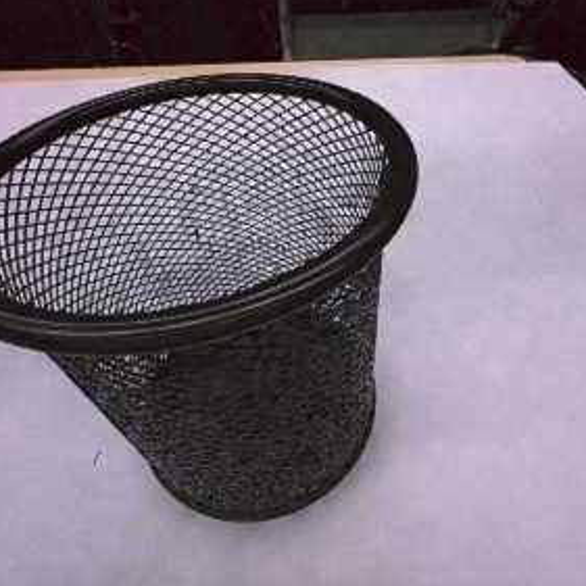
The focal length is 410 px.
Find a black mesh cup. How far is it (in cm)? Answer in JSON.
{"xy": [295, 376], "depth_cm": 7.6}
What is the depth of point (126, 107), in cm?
10.6
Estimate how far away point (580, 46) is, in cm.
93.3
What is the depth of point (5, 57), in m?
1.319
